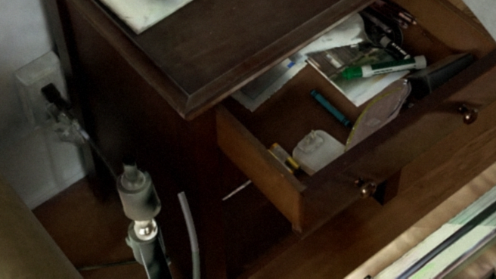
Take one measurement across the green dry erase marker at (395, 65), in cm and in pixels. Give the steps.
Physical size ≈ 9.3 cm
Edge pixels: (362, 71), (426, 61)
Apparent size = √((426 − 362)² + (71 − 61)²) = 65 px
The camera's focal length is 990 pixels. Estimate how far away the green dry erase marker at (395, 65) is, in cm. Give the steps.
Depth = focal length × physical size ÷ apparent size = 990 × 9.3 ÷ 65 = 141.6 cm
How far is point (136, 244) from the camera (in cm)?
70.6
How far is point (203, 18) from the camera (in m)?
1.338
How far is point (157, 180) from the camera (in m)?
1.559
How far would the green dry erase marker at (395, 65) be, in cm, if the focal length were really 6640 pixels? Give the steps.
Depth = focal length × physical size ÷ apparent size = 6640 × 9.3 ÷ 65 = 950.0 cm
